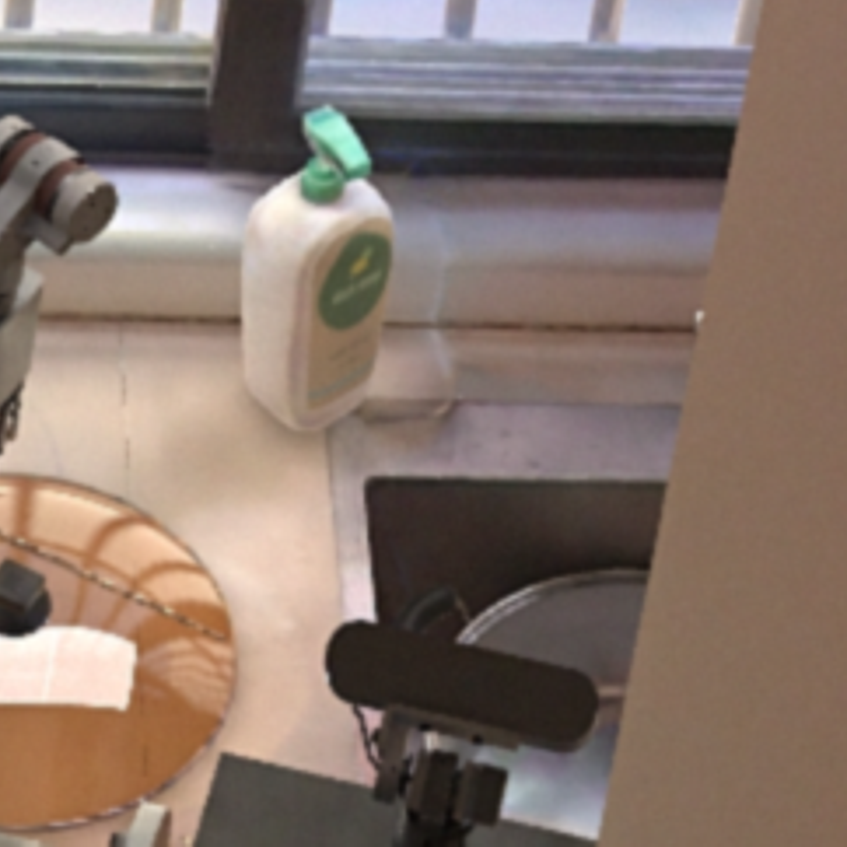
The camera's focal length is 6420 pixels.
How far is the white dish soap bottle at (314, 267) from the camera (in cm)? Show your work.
Physical size ≈ 10.5 cm
Endpoints: (241, 260), (391, 275)
Size in the image = √((391 - 241)² + (275 - 260)²) = 151 px
Depth = focal length · physical size / size in the image = 6420 · 10.5 / 151 = 446.4 cm
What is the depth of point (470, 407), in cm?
459.2
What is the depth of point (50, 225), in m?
4.179
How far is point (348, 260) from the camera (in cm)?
444.3
